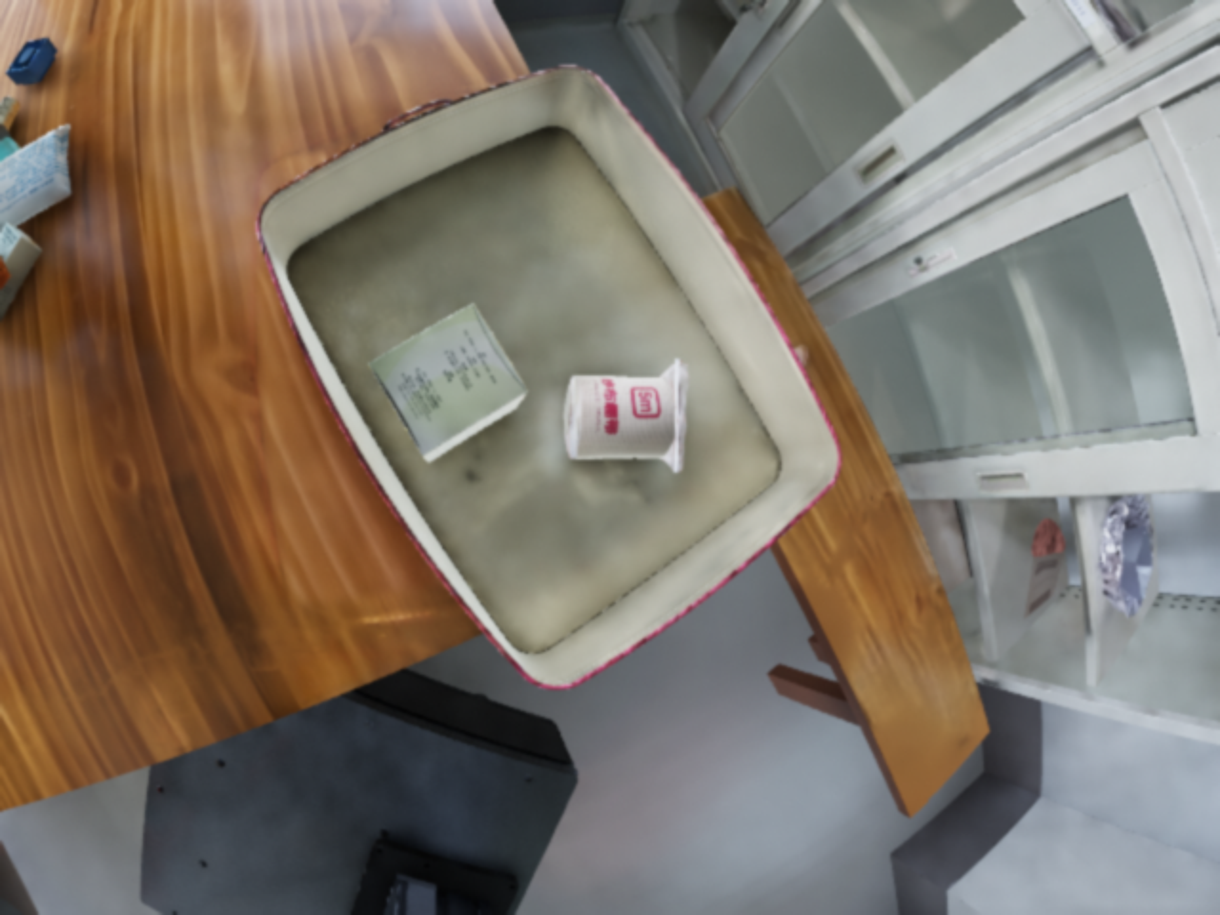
[request] Looking at the picture, what's the actual width of the green medicine carton seen at column 445, row 397? In centimetres, please. No need to be exact.
[reply] Roughly 5 cm
